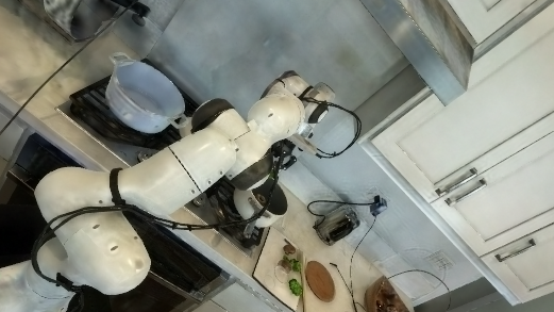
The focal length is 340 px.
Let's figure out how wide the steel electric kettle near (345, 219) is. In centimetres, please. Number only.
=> 20
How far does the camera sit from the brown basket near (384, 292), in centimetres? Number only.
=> 181
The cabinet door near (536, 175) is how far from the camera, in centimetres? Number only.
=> 119
